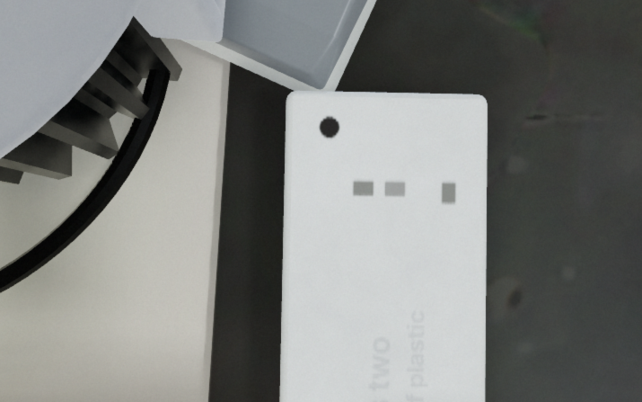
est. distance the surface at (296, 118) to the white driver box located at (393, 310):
0.031 m
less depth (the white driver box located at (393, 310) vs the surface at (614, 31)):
the white driver box located at (393, 310)
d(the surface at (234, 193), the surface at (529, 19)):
0.061 m
